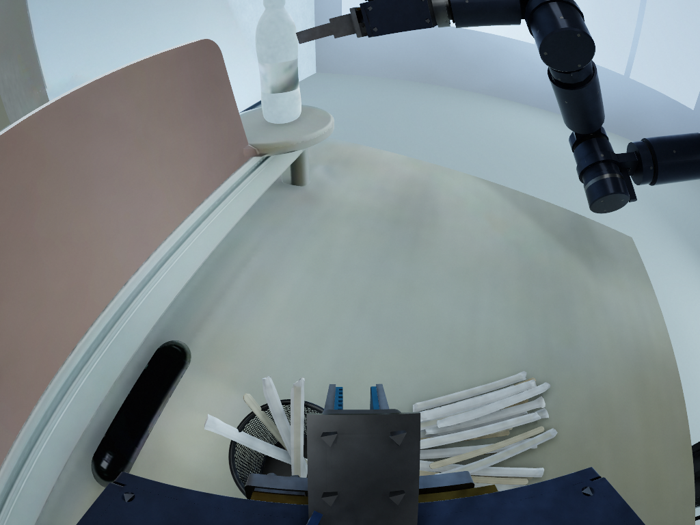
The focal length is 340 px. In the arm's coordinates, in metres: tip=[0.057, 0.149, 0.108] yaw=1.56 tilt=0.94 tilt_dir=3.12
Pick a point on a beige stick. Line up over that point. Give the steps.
Beige stick: at (273, 431)
Spot straight below the gripper: (351, 458)
Offset right in the image ≈ -0.063 m
Offset up in the image ≈ 0.003 m
Image right, in the arm's axes = (cos(yaw), sin(yaw)) = (cos(1.56), sin(1.56)) = (0.011, 1.000)
Image up, in the arm's axes = (-sin(yaw), cos(yaw)) = (-1.000, 0.011)
Move = offset right × image right + offset up × image up = -0.063 × (0.011, 1.000) + 0.003 × (-1.000, 0.011) = (-0.004, -0.063) m
Goal = tip + move = (0.057, 0.149) + (-0.004, -0.063) = (0.053, 0.086) m
Distance to move = √((-0.004)² + (-0.063)²) = 0.063 m
Lined up to begin with (within 0.02 m)? 0.063 ≥ 0.02, so no
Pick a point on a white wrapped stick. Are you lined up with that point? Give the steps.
White wrapped stick: at (296, 437)
Spot straight below the gripper: (351, 458)
Offset right in the image ≈ -0.045 m
Offset up in the image ≈ -0.001 m
Image right, in the arm's axes = (cos(yaw), sin(yaw)) = (cos(1.56), sin(1.56)) = (0.011, 1.000)
Image up, in the arm's axes = (-sin(yaw), cos(yaw)) = (-1.000, 0.011)
Move = offset right × image right + offset up × image up = -0.045 × (0.011, 1.000) + (-0.001) × (-1.000, 0.011) = (0.001, -0.045) m
Goal = tip + move = (0.057, 0.149) + (0.001, -0.045) = (0.058, 0.104) m
Distance to move = √(0.001² + (-0.045)²) = 0.045 m
Lined up (within 0.02 m)? 0.045 ≥ 0.02, so no
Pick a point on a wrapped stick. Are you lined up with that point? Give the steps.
Wrapped stick: at (531, 406)
Spot straight below the gripper: (351, 458)
Offset right in the image ≈ 0.206 m
Offset up in the image ≈ 0.039 m
Image right, in the arm's axes = (cos(yaw), sin(yaw)) = (cos(1.56), sin(1.56)) = (0.011, 1.000)
Image up, in the arm's axes = (-sin(yaw), cos(yaw)) = (-1.000, 0.011)
Move = offset right × image right + offset up × image up = 0.206 × (0.011, 1.000) + 0.039 × (-1.000, 0.011) = (-0.037, 0.206) m
Goal = tip + move = (0.057, 0.149) + (-0.037, 0.206) = (0.020, 0.355) m
Distance to move = √((-0.037)² + 0.206²) = 0.209 m
Lined up (within 0.02 m)? 0.209 ≥ 0.02, so no
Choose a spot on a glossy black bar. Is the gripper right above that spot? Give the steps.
Glossy black bar: at (173, 363)
Spot straight below the gripper: (351, 458)
Offset right in the image ≈ -0.218 m
Offset up in the image ≈ 0.098 m
Image right, in the arm's axes = (cos(yaw), sin(yaw)) = (cos(1.56), sin(1.56)) = (0.011, 1.000)
Image up, in the arm's axes = (-sin(yaw), cos(yaw)) = (-1.000, 0.011)
Move = offset right × image right + offset up × image up = -0.218 × (0.011, 1.000) + 0.098 × (-1.000, 0.011) = (-0.100, -0.217) m
Goal = tip + move = (0.057, 0.149) + (-0.100, -0.217) = (-0.043, -0.068) m
Distance to move = √((-0.100)² + (-0.217)²) = 0.239 m
Lined up (within 0.02 m)? 0.239 ≥ 0.02, so no
